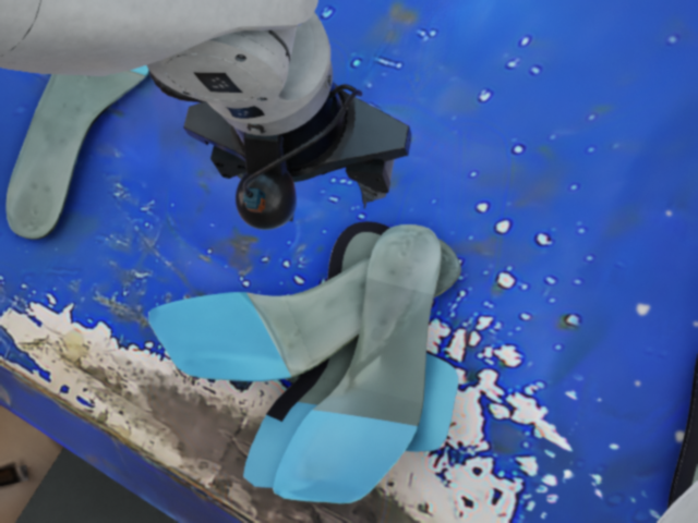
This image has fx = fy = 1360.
[request] How far is the spot at pixel (x=76, y=220) from me, looking through this camera?
A) 161.4 cm
B) 108.6 cm
[reply] B
[request] What distance separates the spot at pixel (x=585, y=189) from the camera?
A) 172.7 cm
B) 104.8 cm
[reply] B
[request] Need depth of the spot at pixel (x=111, y=150) from the camera.
A) 69.9 cm
B) 110.0 cm
[reply] B
[request] What is the distance between the camera and the spot at pixel (x=624, y=303)?
A) 67.2 cm
B) 101.9 cm
C) 44.3 cm
[reply] B
[request] Where along the depth axis is the spot at pixel (x=88, y=447), counting from the camera?
A) 109.9 cm
B) 77.7 cm
[reply] A
[request] Work out how far the spot at pixel (x=495, y=21) is from the camera's viewpoint.
A) 109.7 cm
B) 203.8 cm
[reply] A
